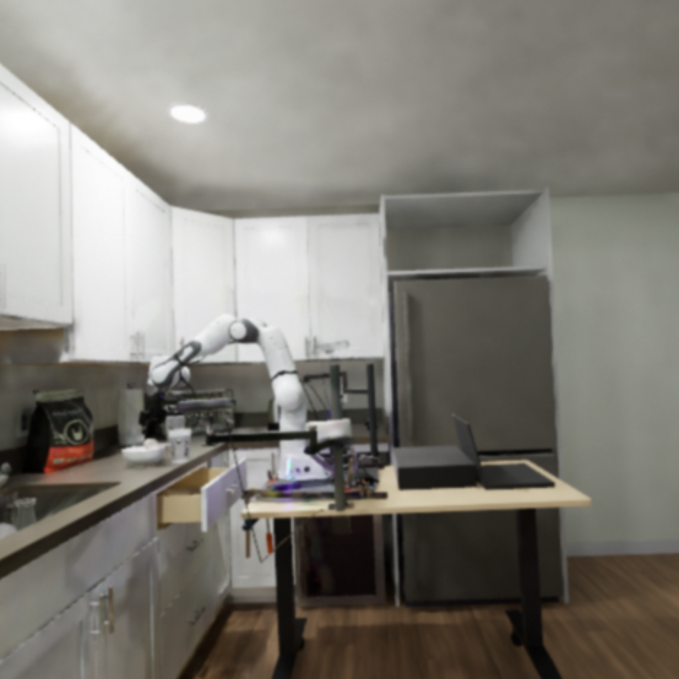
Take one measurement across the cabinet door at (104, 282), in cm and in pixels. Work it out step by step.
True span ≈ 88.6 cm
Edges: (104, 152), (104, 360)
Span in the image = 360 − 152 = 208 px
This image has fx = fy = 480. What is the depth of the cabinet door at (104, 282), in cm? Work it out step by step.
Depth = focal length × true span ÷ span in the image = 480 × 88.6 ÷ 208 = 204.5 cm
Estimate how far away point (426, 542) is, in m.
2.573
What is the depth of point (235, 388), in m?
3.305
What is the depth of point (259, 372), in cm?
330.7
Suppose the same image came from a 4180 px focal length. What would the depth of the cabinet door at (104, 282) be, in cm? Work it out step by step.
Depth = focal length × true span ÷ span in the image = 4180 × 88.6 ÷ 208 = 1780.5 cm
